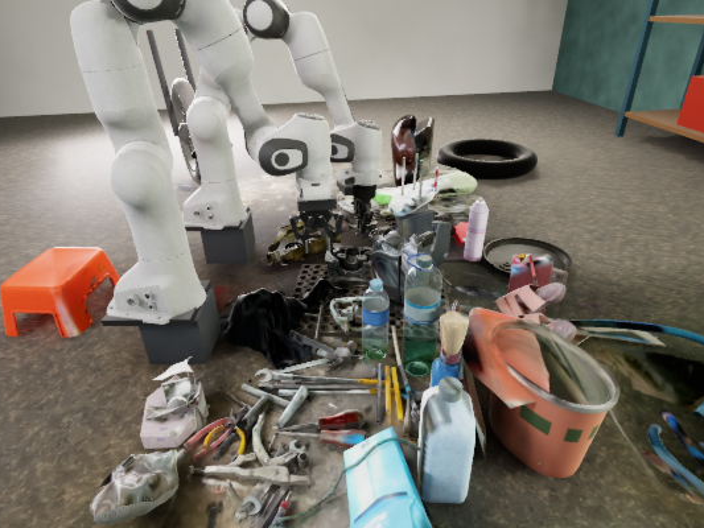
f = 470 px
For this image, determine the depth of the spot at column 572, row 186.
Answer: The z-distance from the camera to the spot at column 572, row 186 is 214.3 cm.
which is deeper the black tyre at column 518, row 168 or the red handled screwdriver at column 353, row 417
Answer: Of the black tyre at column 518, row 168 and the red handled screwdriver at column 353, row 417, the camera is farther from the black tyre.
At what distance from the camera does the orange bucket at column 589, row 394 appear?
Answer: Relative to the camera, the orange bucket at column 589, row 394 sits at a depth of 84.3 cm.
What is the depth value of the orange plastic stool at column 78, row 269?
Answer: The orange plastic stool at column 78, row 269 is at a depth of 127.2 cm.
What's the distance to the green liquid bottle at column 423, row 312 from the camera position?
Answer: The camera is separated from the green liquid bottle at column 423, row 312 by 98.9 cm.
Depth reading at the black cloth at column 275, row 318?
Answer: From the lens, the black cloth at column 275, row 318 is about 117.9 cm away.
camera to the spot at column 71, row 383 distance pls
Answer: From the viewpoint of this photo, the spot at column 71, row 383 is 109.1 cm away.
Is the spot at column 256, row 506 nearer the camera than the spot at column 274, row 258, or is it the reverse?
Answer: Looking at the spot at column 256, row 506 and the spot at column 274, row 258, what sits nearer the lens is the spot at column 256, row 506.
